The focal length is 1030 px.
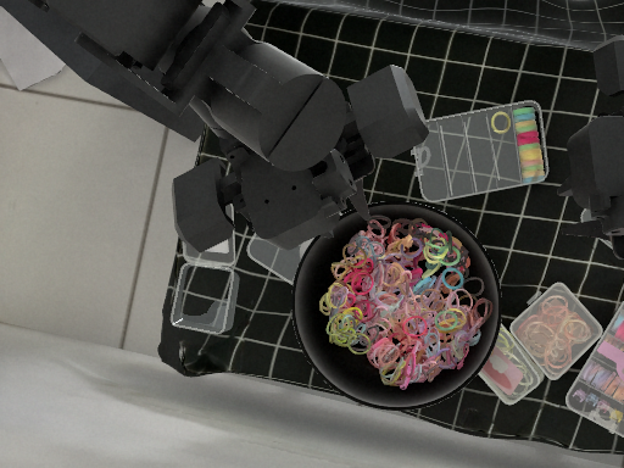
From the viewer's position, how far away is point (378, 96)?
2.222ft

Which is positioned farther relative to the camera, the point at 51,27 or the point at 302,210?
the point at 51,27

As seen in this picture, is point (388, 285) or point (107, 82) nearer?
point (388, 285)

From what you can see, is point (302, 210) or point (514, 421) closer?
point (302, 210)

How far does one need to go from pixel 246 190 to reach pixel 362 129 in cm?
8.6

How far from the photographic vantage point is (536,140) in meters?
0.936

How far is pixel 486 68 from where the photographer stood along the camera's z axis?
0.957 meters

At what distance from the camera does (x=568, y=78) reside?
0.941 meters

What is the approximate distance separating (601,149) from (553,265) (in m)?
0.353

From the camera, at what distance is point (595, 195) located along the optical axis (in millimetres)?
593

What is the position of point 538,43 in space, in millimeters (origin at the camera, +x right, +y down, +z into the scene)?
(213, -179, 966)

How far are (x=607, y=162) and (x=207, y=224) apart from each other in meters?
0.268

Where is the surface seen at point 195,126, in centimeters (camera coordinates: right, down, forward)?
(-15.4, -14.3, 135.7)

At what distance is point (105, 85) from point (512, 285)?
18.38 inches

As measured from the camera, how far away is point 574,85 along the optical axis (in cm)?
93.9

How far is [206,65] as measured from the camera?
22.89 inches

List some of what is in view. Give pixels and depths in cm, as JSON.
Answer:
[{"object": "small clear hinged box", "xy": [207, 323], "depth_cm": 97.8}, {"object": "clear compartment box", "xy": [467, 144], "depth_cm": 96.1}]

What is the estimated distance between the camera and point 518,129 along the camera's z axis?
3.081ft
